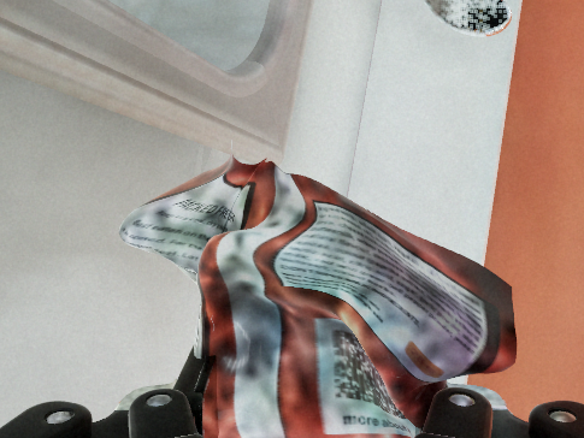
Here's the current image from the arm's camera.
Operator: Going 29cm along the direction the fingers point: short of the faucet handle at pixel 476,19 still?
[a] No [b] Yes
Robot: a
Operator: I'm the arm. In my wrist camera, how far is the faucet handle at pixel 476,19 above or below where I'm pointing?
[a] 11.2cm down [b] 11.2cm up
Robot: b
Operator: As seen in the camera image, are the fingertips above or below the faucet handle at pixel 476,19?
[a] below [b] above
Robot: a
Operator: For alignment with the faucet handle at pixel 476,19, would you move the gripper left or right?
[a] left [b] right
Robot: b
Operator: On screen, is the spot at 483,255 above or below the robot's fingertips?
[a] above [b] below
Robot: a
